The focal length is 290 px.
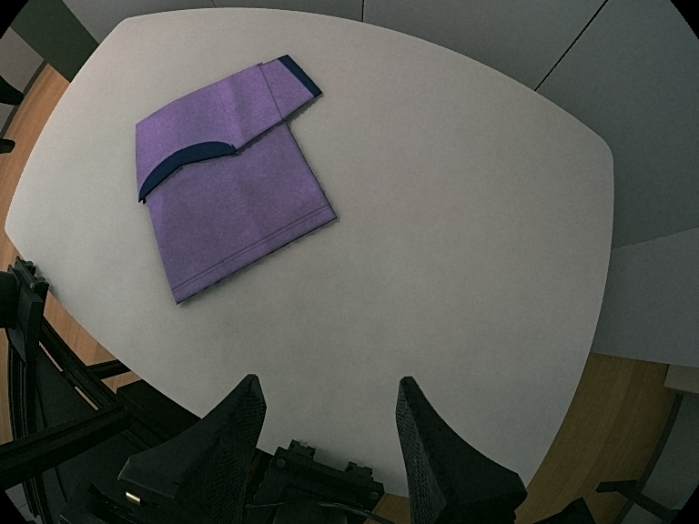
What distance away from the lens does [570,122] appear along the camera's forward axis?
13.53 inches

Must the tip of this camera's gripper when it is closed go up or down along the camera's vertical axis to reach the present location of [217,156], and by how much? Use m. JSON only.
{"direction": "up", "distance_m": 0.191}

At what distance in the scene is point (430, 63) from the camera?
0.352 m

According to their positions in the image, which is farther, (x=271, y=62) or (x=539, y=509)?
(x=539, y=509)

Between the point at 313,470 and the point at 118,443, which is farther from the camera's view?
the point at 118,443

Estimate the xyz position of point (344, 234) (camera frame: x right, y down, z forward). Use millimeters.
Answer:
(-6, -31, 317)

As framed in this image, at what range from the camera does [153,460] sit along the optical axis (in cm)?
5.2

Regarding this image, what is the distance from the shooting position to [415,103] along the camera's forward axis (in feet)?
1.117

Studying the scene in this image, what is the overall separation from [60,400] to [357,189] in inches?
24.18

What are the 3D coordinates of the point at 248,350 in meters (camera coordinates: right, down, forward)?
(-0.115, 0.101, 0.300)

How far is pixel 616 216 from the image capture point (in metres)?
0.489

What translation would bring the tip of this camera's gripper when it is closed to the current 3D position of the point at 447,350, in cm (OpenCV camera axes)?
(12.0, 4.3, 18.4)

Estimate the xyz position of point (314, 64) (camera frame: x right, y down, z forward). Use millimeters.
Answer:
(-52, -292, 350)

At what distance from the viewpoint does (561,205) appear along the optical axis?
0.324 meters

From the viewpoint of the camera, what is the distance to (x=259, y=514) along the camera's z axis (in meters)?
0.203

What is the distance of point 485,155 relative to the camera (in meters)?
0.331

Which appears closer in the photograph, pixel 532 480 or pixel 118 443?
pixel 118 443

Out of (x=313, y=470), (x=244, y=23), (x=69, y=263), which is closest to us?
(x=313, y=470)

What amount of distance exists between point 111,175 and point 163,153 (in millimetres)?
128

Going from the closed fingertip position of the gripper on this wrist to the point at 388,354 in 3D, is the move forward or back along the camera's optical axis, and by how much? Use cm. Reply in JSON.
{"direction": "forward", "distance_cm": 18.4}

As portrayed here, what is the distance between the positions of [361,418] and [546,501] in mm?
1691

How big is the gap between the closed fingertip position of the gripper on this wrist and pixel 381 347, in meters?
0.193

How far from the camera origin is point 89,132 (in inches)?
13.53

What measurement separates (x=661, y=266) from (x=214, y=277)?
3.126ft

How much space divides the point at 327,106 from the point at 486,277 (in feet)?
0.968

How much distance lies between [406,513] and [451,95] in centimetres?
150.7

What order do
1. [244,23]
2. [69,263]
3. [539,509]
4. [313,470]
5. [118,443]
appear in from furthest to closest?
[539,509], [244,23], [69,263], [118,443], [313,470]
